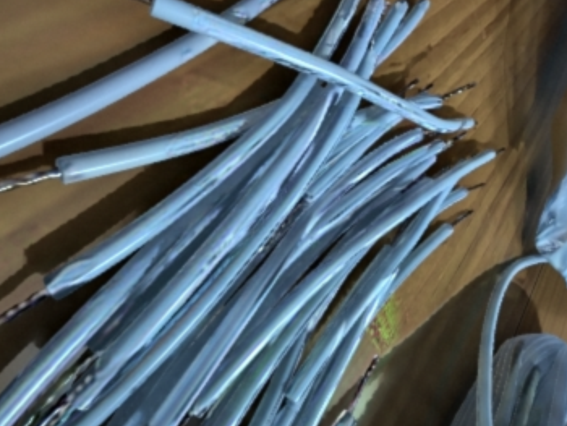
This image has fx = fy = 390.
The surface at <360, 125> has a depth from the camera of ten centimetres.
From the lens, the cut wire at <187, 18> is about six centimetres away.
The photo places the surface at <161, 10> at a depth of six centimetres.
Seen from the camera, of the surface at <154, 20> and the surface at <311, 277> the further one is the surface at <311, 277>.
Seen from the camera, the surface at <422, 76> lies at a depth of twelve centimetres.
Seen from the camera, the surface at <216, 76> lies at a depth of eight centimetres.
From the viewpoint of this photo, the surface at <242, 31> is seven centimetres away.
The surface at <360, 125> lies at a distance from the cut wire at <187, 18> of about five centimetres.
